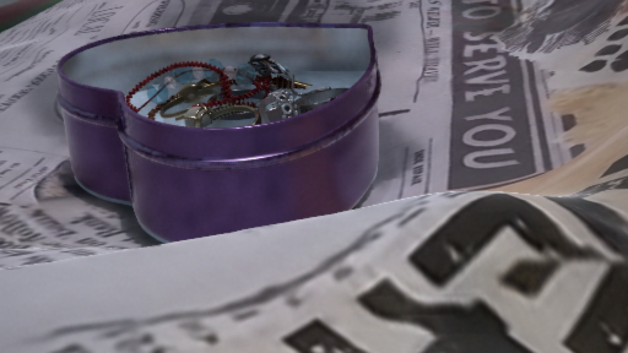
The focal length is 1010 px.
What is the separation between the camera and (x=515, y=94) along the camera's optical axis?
1.145 ft

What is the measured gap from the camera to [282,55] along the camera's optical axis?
35.4 centimetres

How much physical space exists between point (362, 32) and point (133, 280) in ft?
0.621

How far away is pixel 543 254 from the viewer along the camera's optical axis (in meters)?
0.189

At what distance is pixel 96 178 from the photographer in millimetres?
308

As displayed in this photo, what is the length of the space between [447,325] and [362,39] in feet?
0.599

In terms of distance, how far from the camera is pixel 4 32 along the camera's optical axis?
20.64 inches

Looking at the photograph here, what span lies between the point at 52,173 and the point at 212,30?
0.243 feet

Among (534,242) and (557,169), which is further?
(557,169)

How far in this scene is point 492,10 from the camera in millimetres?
438

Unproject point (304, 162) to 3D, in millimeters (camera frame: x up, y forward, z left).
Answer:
(4, 270, 2)

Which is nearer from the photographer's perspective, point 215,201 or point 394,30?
point 215,201

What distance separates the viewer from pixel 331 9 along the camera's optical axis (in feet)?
1.509

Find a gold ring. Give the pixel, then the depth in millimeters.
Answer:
[194, 117], 302 millimeters

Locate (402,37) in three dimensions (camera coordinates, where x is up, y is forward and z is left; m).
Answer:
(0.057, 0.417, -0.037)

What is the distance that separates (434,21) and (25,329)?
0.307 meters

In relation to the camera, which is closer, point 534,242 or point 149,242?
point 534,242

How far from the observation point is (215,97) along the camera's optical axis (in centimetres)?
31.4
